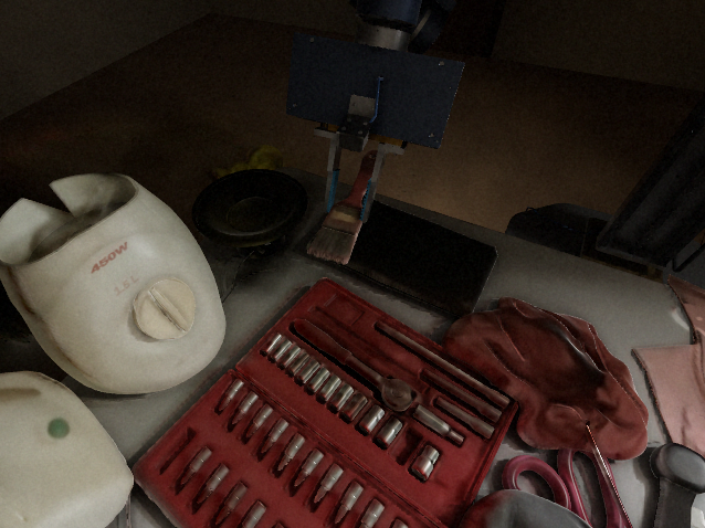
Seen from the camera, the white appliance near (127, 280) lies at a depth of 271 millimetres.
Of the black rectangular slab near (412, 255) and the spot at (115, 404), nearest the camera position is the spot at (115, 404).
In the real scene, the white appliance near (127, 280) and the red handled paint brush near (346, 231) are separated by 221 millimetres, point to point.
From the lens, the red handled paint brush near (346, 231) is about 412 millimetres away.
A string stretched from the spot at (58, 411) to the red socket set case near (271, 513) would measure 187 millimetres.
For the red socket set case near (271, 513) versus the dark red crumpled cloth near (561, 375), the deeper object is the dark red crumpled cloth.
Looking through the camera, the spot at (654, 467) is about 331 millimetres away.
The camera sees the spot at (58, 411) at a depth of 275 millimetres.
